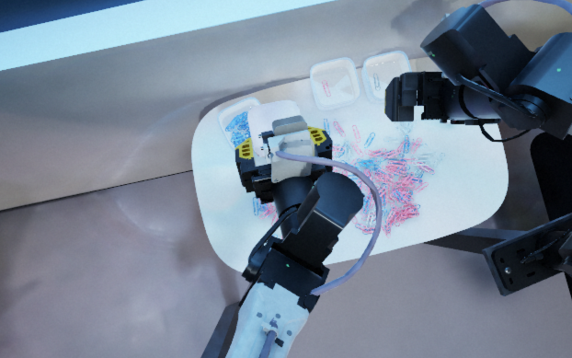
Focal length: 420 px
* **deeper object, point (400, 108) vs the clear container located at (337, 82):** the clear container located at (337, 82)
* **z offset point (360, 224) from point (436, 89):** 159 millimeters
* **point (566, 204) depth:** 906 millimeters
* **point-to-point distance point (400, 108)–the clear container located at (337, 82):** 187 millimeters
